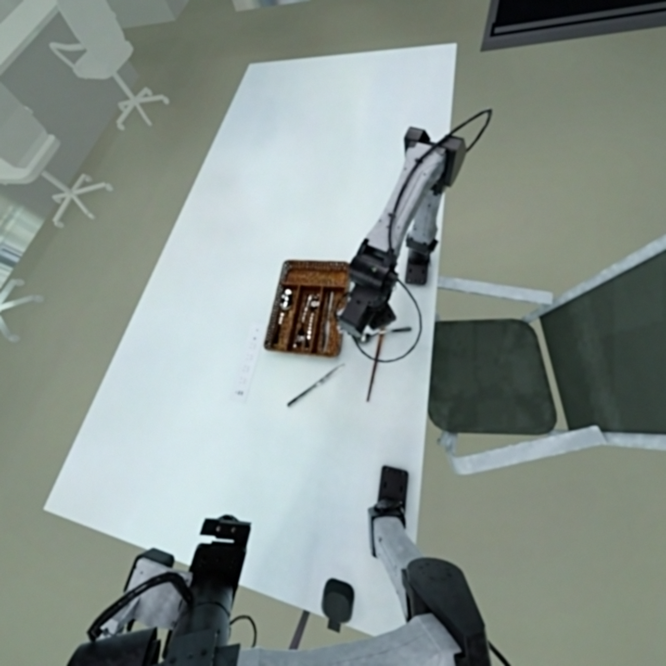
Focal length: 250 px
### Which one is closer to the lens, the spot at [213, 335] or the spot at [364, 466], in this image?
The spot at [364, 466].

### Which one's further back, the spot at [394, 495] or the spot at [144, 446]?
The spot at [144, 446].

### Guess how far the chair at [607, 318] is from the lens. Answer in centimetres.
71.8 cm.

